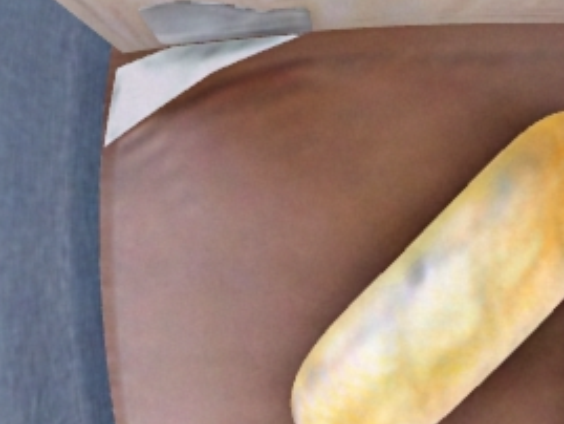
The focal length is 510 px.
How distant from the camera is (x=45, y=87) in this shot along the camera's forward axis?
16.1 cm

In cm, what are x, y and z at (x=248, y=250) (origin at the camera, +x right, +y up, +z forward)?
(-0.9, -1.0, 13.4)

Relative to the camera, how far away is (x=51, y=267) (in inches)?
6.62

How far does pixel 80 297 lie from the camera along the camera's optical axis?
0.184m

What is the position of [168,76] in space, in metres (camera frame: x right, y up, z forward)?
(-0.032, 0.035, 0.134)

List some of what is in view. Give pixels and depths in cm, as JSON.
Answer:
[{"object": "bread", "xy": [370, 370], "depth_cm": 10.1}]

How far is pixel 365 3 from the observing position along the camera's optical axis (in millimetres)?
110

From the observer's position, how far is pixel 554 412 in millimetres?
112

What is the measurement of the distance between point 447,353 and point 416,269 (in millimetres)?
18

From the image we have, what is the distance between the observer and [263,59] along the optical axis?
0.438 feet

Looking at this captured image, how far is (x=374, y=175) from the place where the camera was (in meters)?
0.125

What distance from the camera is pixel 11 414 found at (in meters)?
0.141
